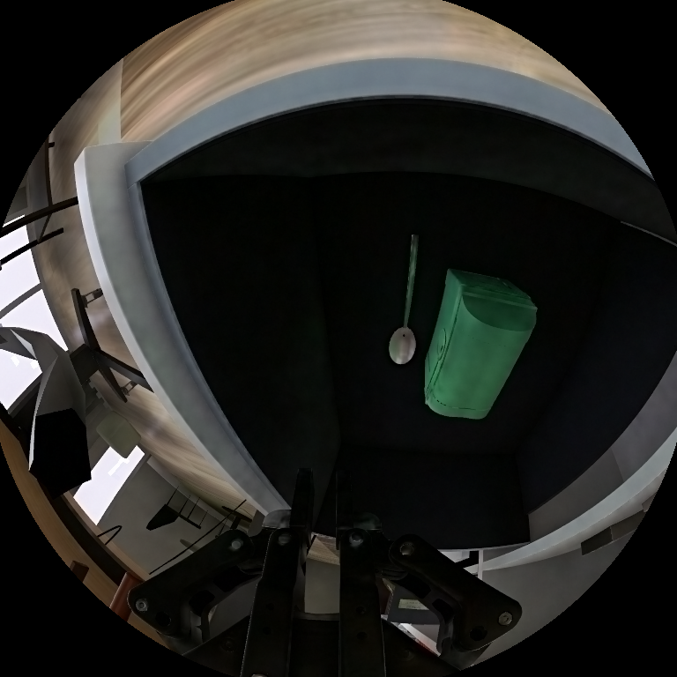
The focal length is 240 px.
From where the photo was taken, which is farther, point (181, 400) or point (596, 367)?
point (596, 367)

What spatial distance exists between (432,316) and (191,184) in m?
0.263

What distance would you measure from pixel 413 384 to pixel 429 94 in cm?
33.9

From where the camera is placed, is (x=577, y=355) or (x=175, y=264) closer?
(x=175, y=264)

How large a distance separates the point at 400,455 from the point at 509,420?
8.53 inches

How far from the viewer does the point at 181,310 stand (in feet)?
0.319

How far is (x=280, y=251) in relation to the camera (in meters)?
0.185

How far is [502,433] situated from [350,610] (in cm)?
43.9

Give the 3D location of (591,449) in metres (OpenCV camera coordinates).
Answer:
(0.317, 0.138, 0.162)

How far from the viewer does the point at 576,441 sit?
197mm

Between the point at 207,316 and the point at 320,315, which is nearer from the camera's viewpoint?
the point at 207,316

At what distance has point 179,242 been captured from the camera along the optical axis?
9.0 centimetres

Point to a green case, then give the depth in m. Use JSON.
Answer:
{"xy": [479, 331], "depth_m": 0.164}

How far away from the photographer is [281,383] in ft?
0.675

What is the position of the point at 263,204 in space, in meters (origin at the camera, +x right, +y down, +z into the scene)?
(-0.054, -0.096, 0.150)

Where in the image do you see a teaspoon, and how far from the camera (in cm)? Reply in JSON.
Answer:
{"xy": [405, 350], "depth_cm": 30.3}

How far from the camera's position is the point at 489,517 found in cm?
28.3

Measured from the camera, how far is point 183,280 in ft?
0.317

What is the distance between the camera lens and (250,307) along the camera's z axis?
0.154m
